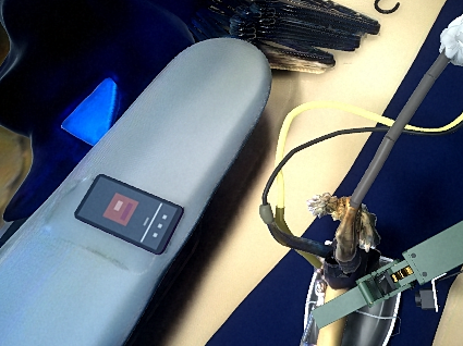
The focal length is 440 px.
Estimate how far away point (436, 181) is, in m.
0.736
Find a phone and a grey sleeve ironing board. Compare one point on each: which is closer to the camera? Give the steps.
Phone: at (116, 206), depth ≈ 64.9 cm
Grey sleeve ironing board: at (178, 132), depth ≈ 71.7 cm
Comparison: 64.9 < 71.7
Closer: phone
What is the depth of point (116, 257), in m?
0.625
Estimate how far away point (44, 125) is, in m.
0.902
